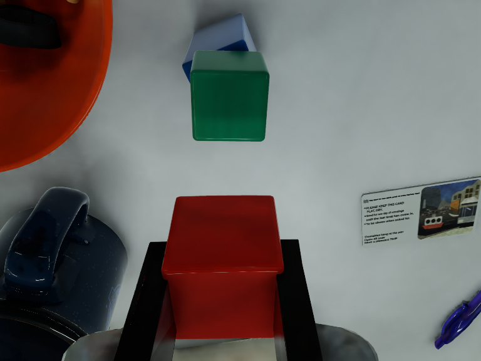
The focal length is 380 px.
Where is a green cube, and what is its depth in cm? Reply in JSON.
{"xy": [220, 106], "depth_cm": 14.4}
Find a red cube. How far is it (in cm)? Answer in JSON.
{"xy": [201, 269], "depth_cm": 9.1}
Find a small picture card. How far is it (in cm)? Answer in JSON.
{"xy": [420, 217], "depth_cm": 28.9}
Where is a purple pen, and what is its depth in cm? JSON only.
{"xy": [459, 318], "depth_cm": 34.9}
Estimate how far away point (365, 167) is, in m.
0.266
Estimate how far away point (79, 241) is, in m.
0.263
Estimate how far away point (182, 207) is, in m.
0.110
